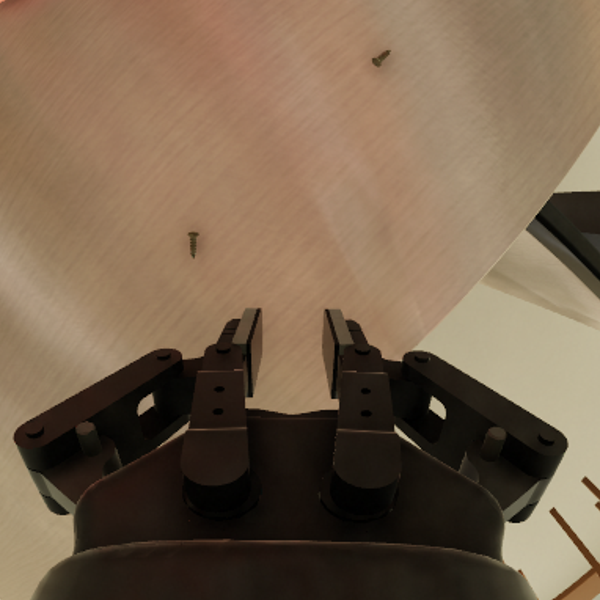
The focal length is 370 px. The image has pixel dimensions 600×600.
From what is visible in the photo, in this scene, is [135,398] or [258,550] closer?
[258,550]

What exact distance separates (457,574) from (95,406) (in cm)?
8.6

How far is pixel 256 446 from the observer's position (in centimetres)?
7.5

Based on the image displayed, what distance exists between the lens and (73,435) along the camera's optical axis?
0.235ft

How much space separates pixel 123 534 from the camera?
4.9cm

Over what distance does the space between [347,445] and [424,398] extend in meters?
0.05

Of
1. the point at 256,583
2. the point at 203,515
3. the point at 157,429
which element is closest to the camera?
the point at 256,583

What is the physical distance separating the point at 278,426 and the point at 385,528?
35mm

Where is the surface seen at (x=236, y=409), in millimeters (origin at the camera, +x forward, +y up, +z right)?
(78, -24, -14)

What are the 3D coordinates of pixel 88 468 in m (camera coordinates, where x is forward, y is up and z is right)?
(0.069, -0.040, -0.048)

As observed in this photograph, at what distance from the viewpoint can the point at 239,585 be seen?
0.074 ft

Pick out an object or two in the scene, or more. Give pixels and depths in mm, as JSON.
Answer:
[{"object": "open cabinet door", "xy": [566, 259], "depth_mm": 312}]

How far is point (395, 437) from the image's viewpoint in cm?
6.6

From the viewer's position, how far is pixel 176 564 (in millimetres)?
24

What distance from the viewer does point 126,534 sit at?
4.9 cm

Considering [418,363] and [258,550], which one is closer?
[258,550]

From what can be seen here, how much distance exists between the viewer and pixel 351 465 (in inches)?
2.31

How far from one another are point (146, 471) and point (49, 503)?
0.04 metres
